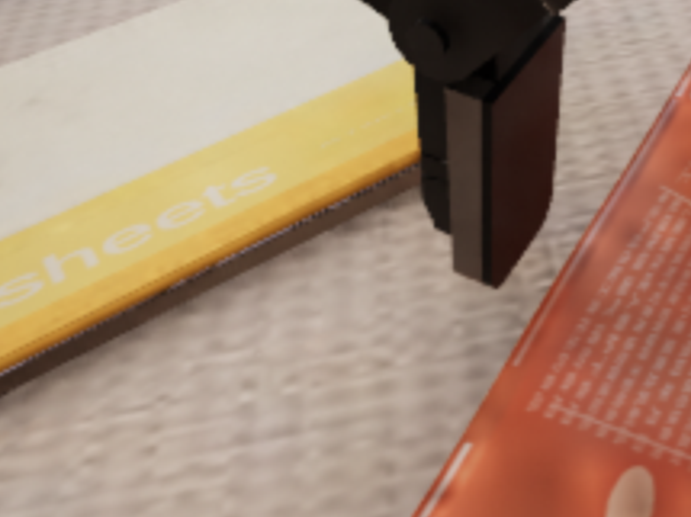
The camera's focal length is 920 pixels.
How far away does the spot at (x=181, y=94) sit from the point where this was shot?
339 millimetres
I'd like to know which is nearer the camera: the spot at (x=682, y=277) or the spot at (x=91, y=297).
the spot at (x=682, y=277)
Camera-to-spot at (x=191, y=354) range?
267 millimetres
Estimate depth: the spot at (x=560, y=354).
163 millimetres
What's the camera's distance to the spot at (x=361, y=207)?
290 millimetres
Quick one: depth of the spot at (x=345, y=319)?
261 millimetres
